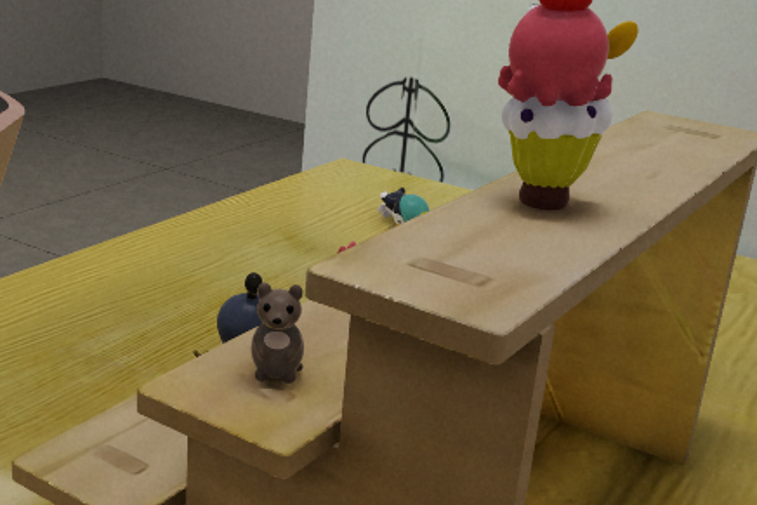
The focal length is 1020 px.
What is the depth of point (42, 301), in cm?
64.8
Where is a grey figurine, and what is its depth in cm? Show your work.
Pixel: (273, 353)
Endpoints: (276, 288), (276, 378)
Size in the image = 378 - 288 = 90 px
True size: about 3.1 cm
Depth = focal length * true size / size in the image = 1020 * 3.1 / 90 = 35.1 cm
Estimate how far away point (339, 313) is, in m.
0.405
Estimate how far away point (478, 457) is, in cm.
29.5
